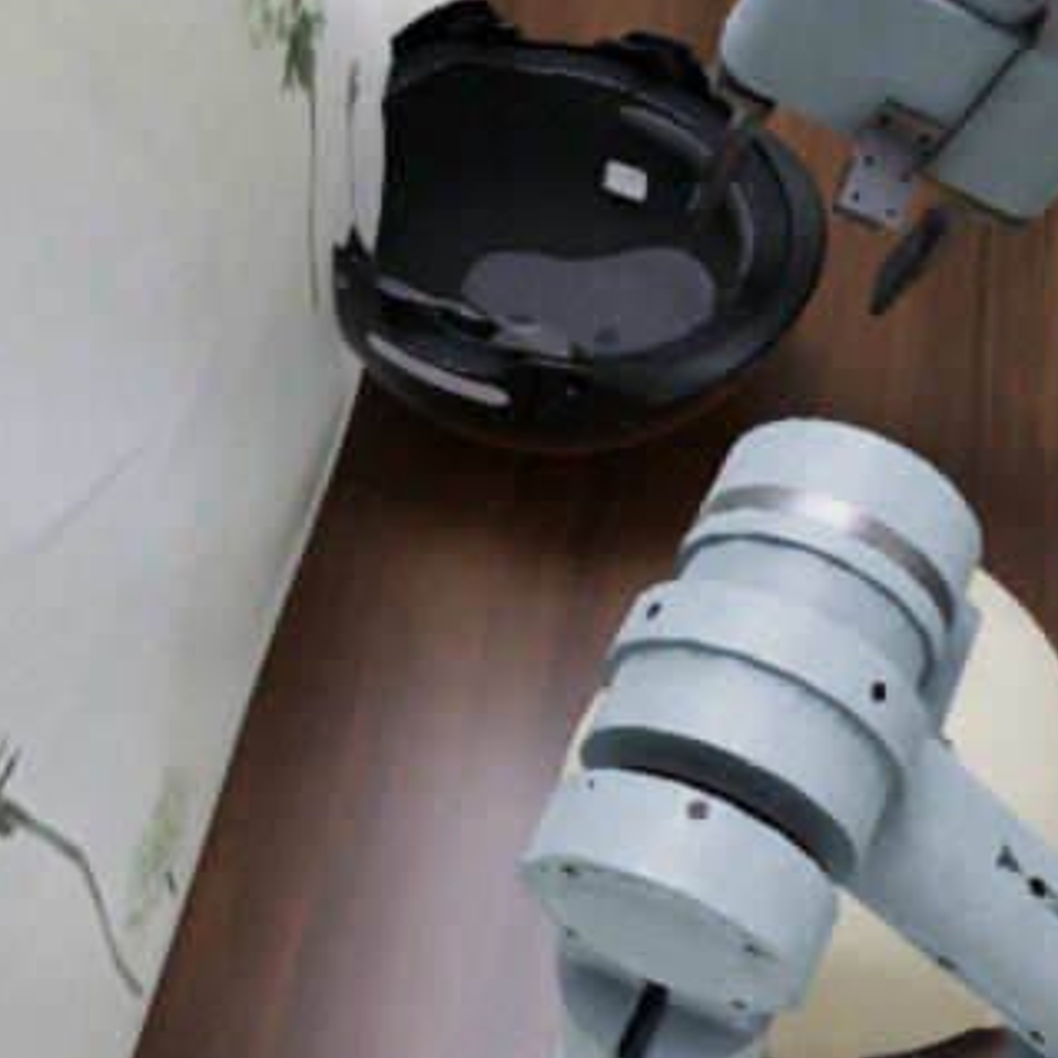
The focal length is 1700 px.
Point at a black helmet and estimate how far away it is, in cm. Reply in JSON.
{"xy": [568, 174], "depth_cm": 89.6}
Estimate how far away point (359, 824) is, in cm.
76.2
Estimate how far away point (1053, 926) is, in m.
0.315
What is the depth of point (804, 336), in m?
0.926
